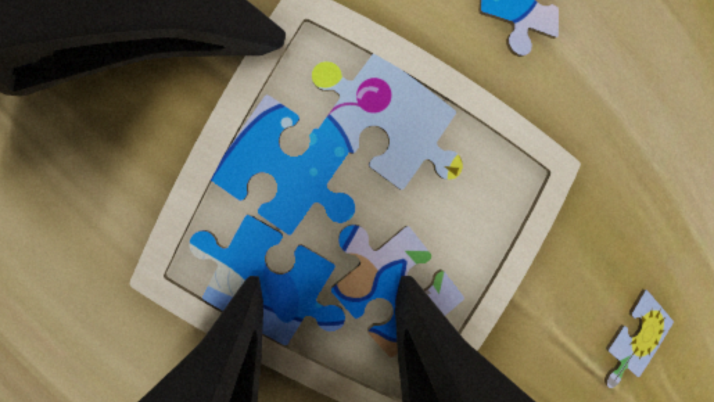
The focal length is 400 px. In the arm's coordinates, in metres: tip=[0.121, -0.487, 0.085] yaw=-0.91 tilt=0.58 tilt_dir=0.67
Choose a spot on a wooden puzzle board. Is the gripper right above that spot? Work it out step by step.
Wooden puzzle board: pixel (503, 183)
Spot straight below the gripper: (329, 286)
Error right in the image ≈ 0.055 m
Error up in the image ≈ 0.031 m
Image right, in the arm's axes = (cos(yaw), sin(yaw)) = (cos(-0.91), sin(-0.91)) = (0.614, -0.790)
Image up, in the arm's axes = (-sin(yaw), cos(yaw)) = (0.790, 0.614)
Move = error right × image right + error up × image up = 0.055 × (0.614, -0.790) + 0.031 × (0.790, 0.614) = (0.058, -0.024) m
Goal = tip + move = (0.121, -0.487) + (0.058, -0.024) = (0.179, -0.511) m
Distance to move = √(0.058² + (-0.024)²) = 0.063 m
Lined up (within 0.02 m)? 0.063 ≥ 0.02, so no
